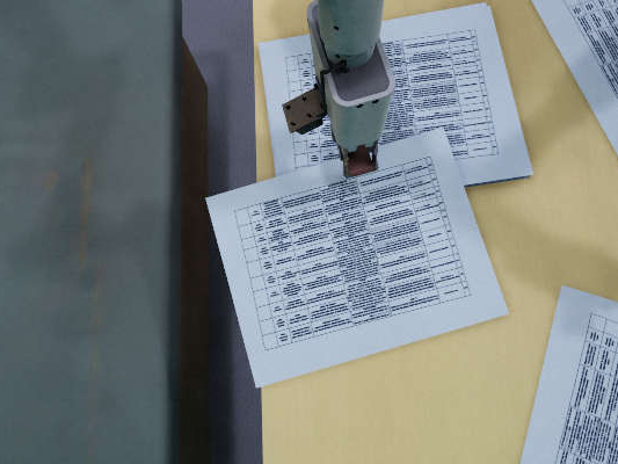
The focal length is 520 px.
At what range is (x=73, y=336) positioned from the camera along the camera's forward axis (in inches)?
34.07

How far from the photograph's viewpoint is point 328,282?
0.563 meters

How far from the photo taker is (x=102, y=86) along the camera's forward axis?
969 mm

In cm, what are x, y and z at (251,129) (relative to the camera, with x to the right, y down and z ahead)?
(-16.0, -28.3, 142.0)

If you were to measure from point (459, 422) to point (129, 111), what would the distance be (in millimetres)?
771

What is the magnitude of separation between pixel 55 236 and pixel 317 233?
570 millimetres

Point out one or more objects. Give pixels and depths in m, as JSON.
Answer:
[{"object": "printed paper sheet", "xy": [470, 77], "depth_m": 0.602}]

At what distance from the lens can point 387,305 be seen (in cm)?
55.5

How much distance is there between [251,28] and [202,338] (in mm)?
888

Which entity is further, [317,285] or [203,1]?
[203,1]

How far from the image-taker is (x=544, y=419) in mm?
525

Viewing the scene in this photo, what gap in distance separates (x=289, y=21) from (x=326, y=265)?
1.033 ft

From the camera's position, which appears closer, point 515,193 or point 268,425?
point 268,425

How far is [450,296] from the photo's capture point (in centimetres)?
55.4

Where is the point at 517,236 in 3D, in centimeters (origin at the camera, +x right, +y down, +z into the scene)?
(23.0, 0.4, 57.1)

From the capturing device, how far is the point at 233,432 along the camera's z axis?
1.244 m

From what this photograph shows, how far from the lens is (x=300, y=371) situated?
0.548 m

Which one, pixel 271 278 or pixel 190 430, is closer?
pixel 271 278
